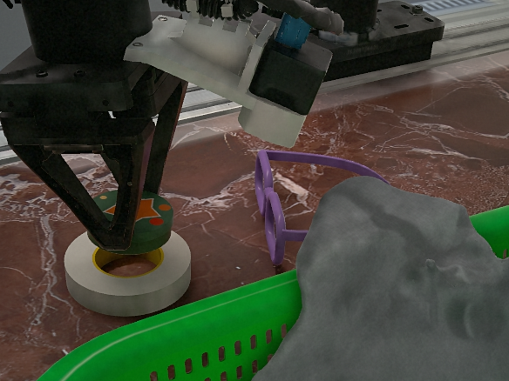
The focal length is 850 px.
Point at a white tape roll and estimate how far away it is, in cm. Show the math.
Position in the image: (145, 288)
Edge pixels: (65, 274), (190, 273)
Span in the image = sqrt((190 - 65)**2 + (274 - 273)**2) = 125 px
Actual span ~ 7.0 cm
Depth = focal length * actual span / span in the image = 850 * 7.0 / 125 = 47.6 cm
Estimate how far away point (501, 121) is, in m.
0.713
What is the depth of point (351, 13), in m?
0.723
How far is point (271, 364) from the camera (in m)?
0.338
